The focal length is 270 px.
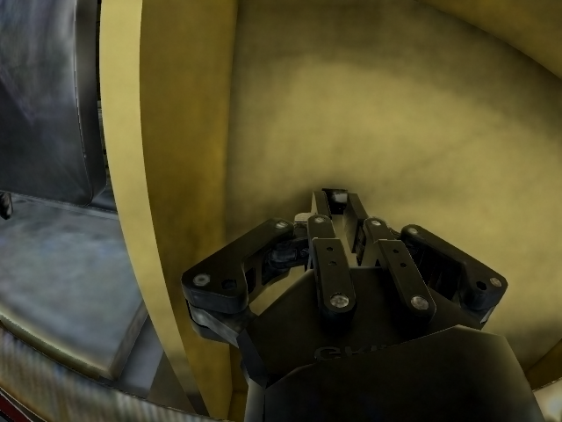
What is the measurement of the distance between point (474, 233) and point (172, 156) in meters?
0.224

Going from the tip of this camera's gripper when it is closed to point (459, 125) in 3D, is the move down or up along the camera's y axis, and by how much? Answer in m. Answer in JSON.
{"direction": "up", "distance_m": 0.052}

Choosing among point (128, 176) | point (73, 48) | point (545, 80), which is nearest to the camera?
point (128, 176)

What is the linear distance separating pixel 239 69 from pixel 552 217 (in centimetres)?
30.2

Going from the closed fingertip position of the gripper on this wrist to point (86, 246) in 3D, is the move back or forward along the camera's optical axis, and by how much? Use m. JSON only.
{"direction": "forward", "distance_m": 0.025}

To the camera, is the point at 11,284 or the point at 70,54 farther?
the point at 11,284

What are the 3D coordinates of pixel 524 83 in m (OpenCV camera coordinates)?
(0.168, -0.088, 0.118)

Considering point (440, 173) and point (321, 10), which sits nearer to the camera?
point (321, 10)

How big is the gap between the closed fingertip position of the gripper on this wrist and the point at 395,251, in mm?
76

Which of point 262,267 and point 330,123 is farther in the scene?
point 330,123

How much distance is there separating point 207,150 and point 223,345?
205 millimetres

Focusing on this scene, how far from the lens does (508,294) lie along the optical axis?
225 mm

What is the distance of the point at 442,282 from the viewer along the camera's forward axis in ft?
0.368

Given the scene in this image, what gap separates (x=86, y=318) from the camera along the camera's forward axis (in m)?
0.140

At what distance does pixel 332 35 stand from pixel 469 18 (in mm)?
84

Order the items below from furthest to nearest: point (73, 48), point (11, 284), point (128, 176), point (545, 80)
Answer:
point (11, 284)
point (545, 80)
point (73, 48)
point (128, 176)

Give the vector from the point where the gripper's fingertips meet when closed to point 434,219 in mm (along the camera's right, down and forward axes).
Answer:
(81, 9, 10)

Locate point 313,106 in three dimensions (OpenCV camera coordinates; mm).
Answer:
(19, -60, 148)

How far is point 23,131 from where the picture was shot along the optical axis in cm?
11.3

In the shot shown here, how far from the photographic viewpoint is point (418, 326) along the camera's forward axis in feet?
0.230

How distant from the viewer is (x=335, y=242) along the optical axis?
0.102 meters

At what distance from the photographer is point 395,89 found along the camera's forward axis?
0.138 meters

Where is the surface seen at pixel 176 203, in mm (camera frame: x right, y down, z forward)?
(-38, -3, 95)

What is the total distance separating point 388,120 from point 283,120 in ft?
0.208

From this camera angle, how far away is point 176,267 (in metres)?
0.101

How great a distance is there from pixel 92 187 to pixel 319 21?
16.0cm

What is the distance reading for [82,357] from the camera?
11.7 centimetres
